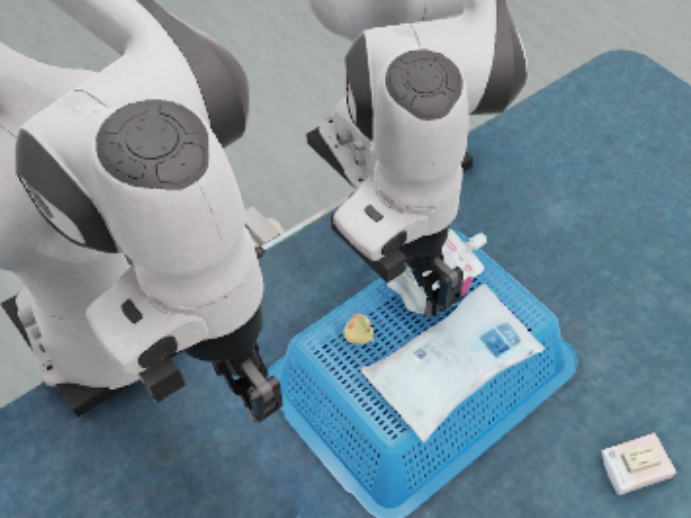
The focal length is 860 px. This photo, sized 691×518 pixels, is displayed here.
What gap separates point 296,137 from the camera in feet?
7.944

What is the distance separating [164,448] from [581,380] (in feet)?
1.759

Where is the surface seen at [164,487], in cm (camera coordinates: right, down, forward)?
(-21.4, 27.4, 105.1)

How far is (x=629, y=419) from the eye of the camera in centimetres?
106.8

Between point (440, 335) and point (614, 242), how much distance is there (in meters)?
0.382

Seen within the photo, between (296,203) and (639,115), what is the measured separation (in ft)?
3.556

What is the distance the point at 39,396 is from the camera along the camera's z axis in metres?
1.133

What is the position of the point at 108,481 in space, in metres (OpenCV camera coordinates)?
(-0.282, 0.267, 1.059)

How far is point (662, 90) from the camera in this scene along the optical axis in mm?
1423

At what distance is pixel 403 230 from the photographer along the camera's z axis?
33.12 inches

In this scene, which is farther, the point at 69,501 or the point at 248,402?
the point at 69,501

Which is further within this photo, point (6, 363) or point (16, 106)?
point (6, 363)

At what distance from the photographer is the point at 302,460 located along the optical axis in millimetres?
1061

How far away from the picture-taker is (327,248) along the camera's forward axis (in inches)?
49.34

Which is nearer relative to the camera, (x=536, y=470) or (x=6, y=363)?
(x=536, y=470)

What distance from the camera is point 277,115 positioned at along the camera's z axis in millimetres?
2474

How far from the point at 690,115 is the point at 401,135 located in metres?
0.827
